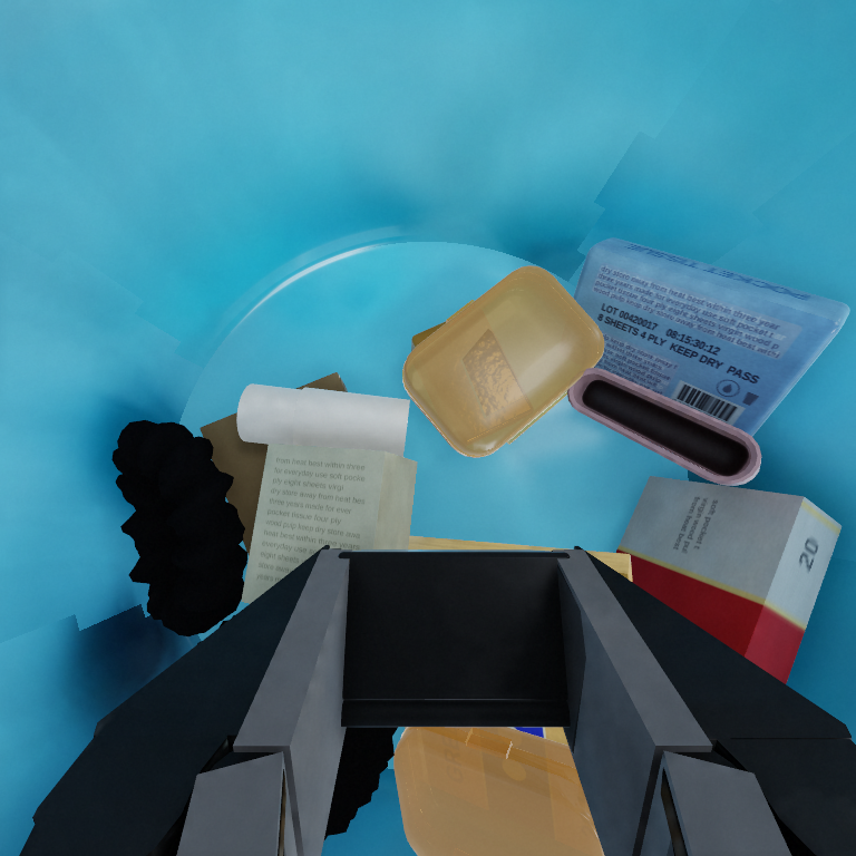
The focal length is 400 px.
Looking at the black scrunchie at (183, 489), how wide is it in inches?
1.4 inches.
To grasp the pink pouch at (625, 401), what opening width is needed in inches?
0.6 inches.
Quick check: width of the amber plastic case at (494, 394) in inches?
1.8 inches.
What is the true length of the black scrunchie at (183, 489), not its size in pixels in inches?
2.7 inches.
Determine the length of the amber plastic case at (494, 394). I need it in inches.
2.5 inches.
